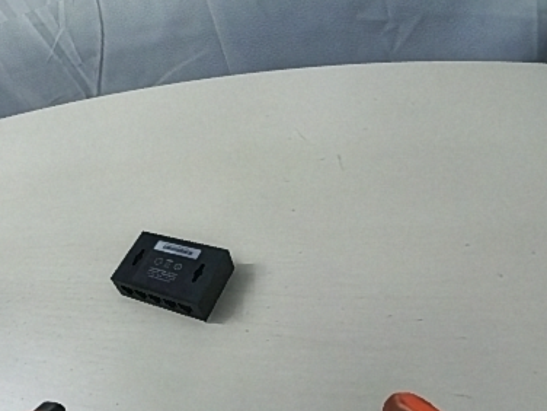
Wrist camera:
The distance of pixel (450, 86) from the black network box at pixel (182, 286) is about 38.0 centimetres.
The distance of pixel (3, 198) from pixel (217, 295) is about 33.4 centimetres.
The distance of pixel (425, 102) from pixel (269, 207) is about 22.2 centimetres.
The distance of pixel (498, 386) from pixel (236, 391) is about 17.3 centimetres.
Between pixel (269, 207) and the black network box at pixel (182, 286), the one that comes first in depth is the black network box at pixel (182, 286).
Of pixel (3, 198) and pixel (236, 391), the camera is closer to pixel (236, 391).
